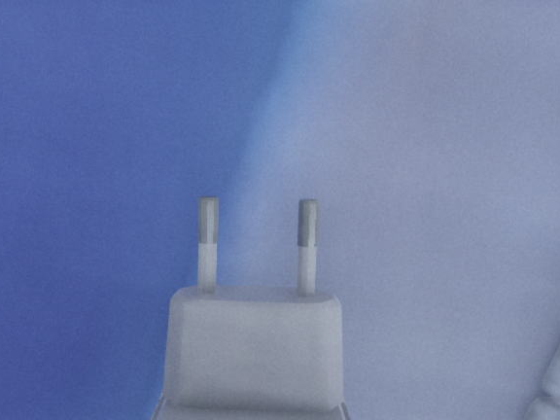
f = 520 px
Measure the straight-line distance from pixel 510,187 to the white charger near 210,351. A rough figure will do.
Answer: roughly 5 inches
Depth to the white charger near 210,351, please. A rough figure will do.
Answer: Looks like 4 inches.
Determine the distance from pixel 299,87 to pixel 250,296. A rough figure will do.
Answer: About 3 inches apart.
What's the camera depth reading for pixel 510,187? A rough figure will do.
Answer: About 7 inches from the camera.
What's the 3D distance pixel 174,190 to pixel 392,391? A rough figure will do.
Answer: That's roughly 4 inches.
What distance is pixel 310,278 from the camera at? A rough figure will do.
Answer: Approximately 4 inches.
